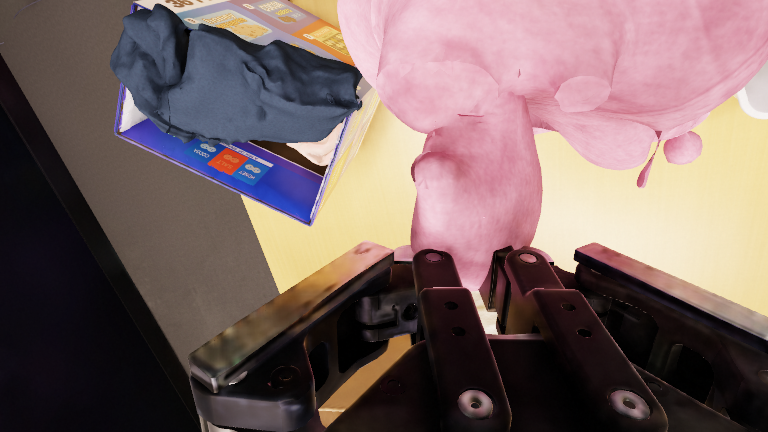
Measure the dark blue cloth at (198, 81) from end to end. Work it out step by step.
Real size ≈ 21.9 cm
Edges: (111, 55), (338, 124)
Apparent size = sqrt((338 - 111)^2 + (124 - 55)^2) = 237 px
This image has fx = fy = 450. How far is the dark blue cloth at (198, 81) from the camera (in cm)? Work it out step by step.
Distance = focal length * real size / apparent size = 450 * 21.9 / 237 = 41.6 cm
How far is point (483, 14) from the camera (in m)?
0.129
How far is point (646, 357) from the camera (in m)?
0.121
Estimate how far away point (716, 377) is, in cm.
9.7
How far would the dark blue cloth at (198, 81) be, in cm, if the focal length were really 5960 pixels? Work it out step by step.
Distance = focal length * real size / apparent size = 5960 * 21.9 / 237 = 550.7 cm
